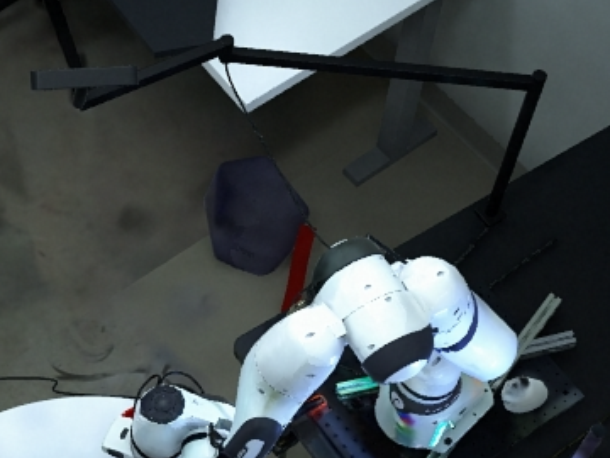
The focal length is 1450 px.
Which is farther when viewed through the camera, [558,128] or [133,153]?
[133,153]

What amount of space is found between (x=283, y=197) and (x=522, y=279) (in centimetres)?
95.5

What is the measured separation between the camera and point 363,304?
79.96 inches

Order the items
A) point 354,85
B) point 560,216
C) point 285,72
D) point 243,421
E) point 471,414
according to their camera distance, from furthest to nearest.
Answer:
point 354,85 → point 285,72 → point 560,216 → point 471,414 → point 243,421

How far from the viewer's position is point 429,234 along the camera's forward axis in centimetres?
293.1

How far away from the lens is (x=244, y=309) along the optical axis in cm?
372.5

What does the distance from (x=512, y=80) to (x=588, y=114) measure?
1056mm

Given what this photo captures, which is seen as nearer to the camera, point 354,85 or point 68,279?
point 68,279

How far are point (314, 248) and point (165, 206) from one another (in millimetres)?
416

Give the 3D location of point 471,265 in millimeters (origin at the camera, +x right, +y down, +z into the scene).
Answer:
(332, 73, 2899)

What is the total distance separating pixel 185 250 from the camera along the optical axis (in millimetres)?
3809

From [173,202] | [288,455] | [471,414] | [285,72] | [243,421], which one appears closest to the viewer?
[243,421]

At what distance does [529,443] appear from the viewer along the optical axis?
2690 millimetres

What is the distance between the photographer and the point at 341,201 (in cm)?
393.9

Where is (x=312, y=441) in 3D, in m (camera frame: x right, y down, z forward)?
(0.014, 0.388, 2.650)

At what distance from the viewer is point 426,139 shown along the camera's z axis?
13.335ft

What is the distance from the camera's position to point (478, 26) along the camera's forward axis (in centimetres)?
376.9

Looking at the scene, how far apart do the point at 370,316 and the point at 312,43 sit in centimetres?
134.9

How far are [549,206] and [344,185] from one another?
1048mm

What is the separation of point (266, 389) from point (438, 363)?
447mm

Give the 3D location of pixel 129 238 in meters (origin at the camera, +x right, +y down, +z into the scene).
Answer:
(-0.462, 0.025, 3.814)

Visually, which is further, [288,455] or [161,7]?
[288,455]

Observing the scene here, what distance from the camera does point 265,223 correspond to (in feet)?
12.168
